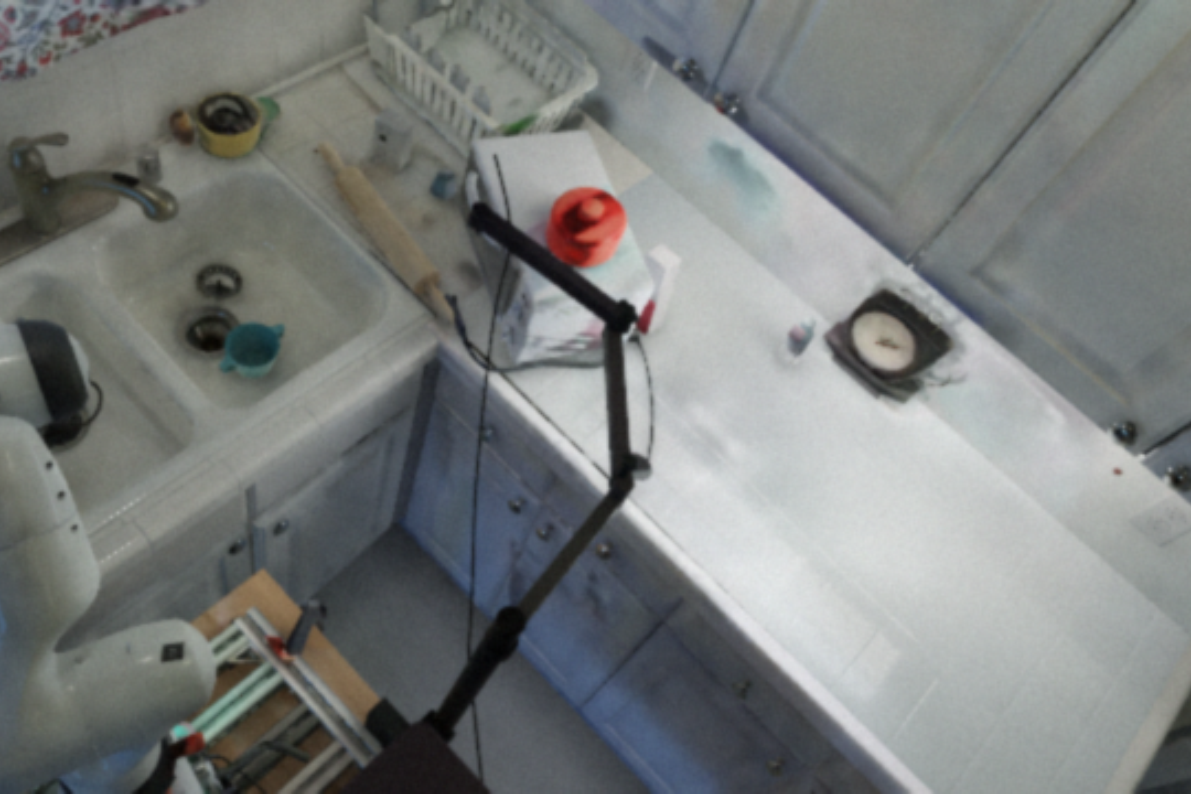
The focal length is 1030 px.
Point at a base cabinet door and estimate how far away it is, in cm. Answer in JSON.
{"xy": [684, 706], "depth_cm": 192.9}
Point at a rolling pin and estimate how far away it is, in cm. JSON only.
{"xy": [373, 219], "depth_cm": 181.8}
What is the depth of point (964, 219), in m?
1.304
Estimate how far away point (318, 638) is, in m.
1.488
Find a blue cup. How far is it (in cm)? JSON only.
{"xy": [248, 356], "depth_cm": 190.4}
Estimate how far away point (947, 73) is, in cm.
121.5
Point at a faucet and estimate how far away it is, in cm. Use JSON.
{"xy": [157, 201], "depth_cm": 156.5}
